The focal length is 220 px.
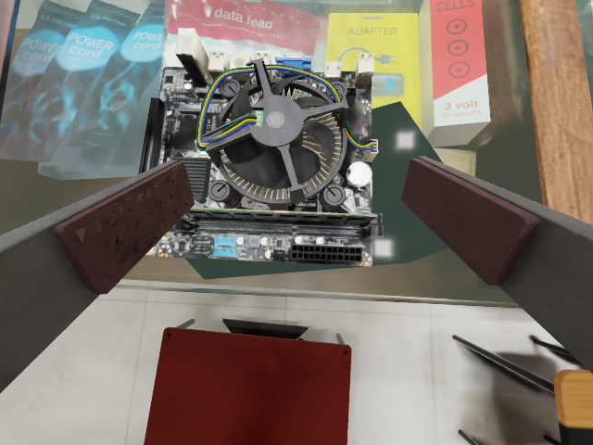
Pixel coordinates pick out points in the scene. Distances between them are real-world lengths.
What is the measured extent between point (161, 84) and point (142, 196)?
18.7 centimetres

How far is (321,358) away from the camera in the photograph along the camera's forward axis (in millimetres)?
635

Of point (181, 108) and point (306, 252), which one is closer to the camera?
point (306, 252)

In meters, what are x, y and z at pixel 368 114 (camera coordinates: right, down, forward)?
(0.061, -0.092, 0.183)

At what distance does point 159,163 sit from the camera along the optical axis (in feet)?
0.605

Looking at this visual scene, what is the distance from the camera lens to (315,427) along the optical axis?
1.995 feet

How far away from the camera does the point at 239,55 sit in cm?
18.1

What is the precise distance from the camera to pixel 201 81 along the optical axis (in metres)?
0.183

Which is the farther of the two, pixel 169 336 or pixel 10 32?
pixel 169 336

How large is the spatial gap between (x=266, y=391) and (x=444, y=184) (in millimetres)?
758

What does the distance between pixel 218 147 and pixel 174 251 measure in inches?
3.68

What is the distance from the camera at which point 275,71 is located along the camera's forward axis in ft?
0.633

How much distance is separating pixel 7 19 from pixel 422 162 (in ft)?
1.252

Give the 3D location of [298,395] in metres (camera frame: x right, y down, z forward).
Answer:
(0.008, 0.489, 0.623)

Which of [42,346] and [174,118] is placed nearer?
[42,346]

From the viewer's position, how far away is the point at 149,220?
0.070 m

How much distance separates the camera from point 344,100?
12.8 centimetres
